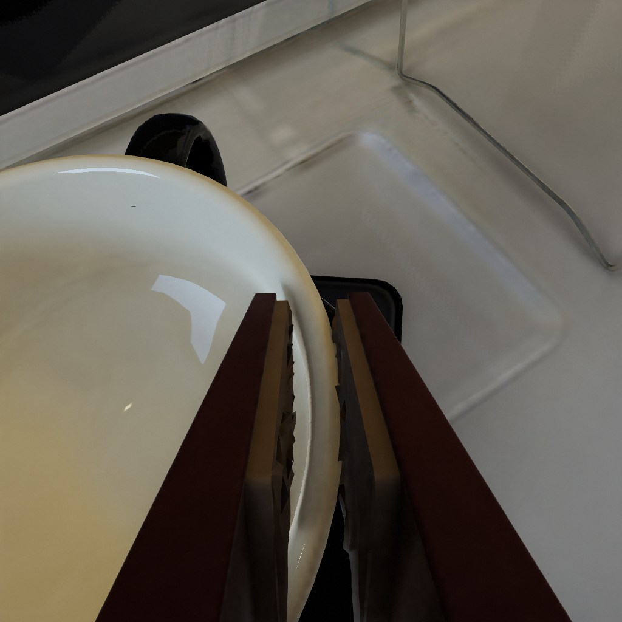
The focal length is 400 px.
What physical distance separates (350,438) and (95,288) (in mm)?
95

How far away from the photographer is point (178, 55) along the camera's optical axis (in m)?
0.221

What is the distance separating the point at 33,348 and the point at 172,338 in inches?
1.44

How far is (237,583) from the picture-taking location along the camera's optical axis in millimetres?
27

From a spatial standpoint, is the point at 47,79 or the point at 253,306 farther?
the point at 47,79

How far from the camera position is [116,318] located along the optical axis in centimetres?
11.4

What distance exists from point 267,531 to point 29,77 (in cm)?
24.8

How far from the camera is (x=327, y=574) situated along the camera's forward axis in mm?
124

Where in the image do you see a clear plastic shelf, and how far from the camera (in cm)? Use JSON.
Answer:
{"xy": [466, 117], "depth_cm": 20.6}

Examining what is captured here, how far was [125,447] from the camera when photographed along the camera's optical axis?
0.110 metres

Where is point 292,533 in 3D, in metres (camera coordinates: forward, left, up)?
(0.053, 0.002, -0.029)

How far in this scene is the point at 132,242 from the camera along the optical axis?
0.102m

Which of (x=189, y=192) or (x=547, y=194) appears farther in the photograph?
(x=547, y=194)

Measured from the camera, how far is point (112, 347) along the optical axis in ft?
0.376

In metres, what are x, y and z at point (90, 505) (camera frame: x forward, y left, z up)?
(0.103, 0.057, -0.050)

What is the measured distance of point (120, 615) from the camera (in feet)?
0.069

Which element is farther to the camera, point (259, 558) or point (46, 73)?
point (46, 73)

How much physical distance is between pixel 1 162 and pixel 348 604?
267 mm
